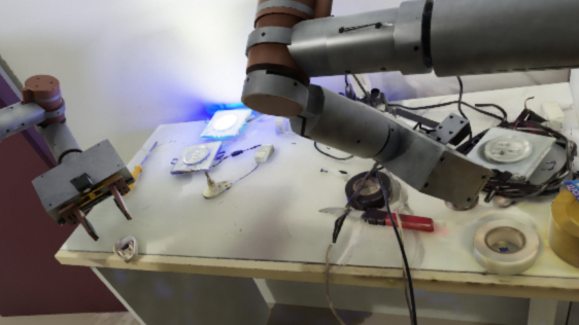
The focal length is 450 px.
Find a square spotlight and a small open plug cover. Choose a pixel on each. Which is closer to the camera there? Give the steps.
Square spotlight: at (501, 150), depth ≈ 60.3 cm
Small open plug cover: at (131, 252), depth ≈ 72.4 cm
Depths: 60.3 < 72.4
Closer: square spotlight
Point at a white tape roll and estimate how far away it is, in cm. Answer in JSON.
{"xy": [513, 230], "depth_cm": 50.7}
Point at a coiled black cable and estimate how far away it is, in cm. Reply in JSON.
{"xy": [496, 189], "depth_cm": 56.0}
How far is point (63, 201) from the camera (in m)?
0.728
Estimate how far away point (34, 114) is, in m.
0.799
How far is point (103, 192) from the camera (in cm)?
76.2
